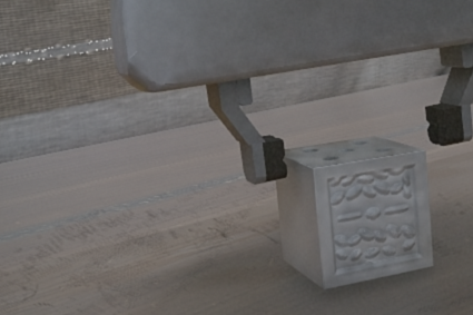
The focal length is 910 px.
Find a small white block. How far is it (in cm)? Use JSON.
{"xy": [361, 190], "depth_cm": 38.6}
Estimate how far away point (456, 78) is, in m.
0.426
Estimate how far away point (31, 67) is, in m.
0.827
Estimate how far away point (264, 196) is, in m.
0.585
